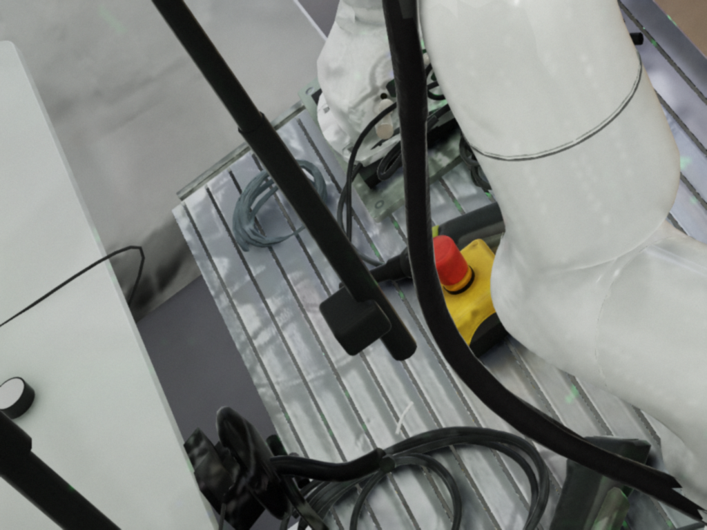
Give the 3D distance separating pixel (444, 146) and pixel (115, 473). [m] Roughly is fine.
0.5 m
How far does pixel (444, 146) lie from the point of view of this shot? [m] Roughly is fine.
2.2 m
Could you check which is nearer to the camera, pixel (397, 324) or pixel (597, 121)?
Pixel (597, 121)
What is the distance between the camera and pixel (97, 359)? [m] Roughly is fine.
2.1 m
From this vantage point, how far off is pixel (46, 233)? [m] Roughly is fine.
2.3 m
